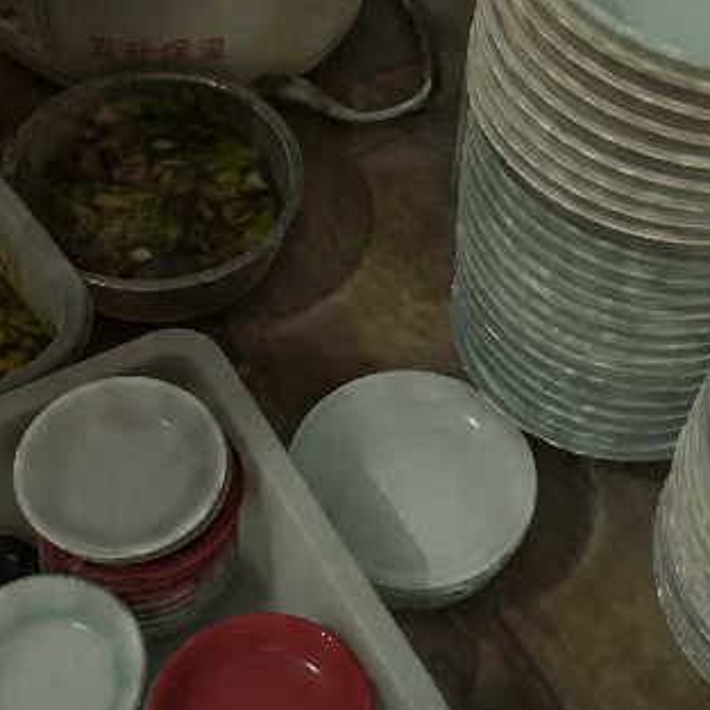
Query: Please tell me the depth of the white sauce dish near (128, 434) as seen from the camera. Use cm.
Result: 63.7 centimeters
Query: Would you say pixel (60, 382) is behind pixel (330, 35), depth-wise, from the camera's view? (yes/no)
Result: No
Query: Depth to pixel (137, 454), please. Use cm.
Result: 63.1 centimeters
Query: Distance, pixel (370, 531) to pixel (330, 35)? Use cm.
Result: 35.5 centimeters
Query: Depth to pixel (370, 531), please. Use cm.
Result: 66.0 centimeters
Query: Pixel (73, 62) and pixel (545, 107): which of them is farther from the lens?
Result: Pixel (73, 62)
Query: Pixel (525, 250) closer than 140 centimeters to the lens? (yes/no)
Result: Yes
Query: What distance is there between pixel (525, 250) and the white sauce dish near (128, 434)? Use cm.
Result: 20.6 centimeters
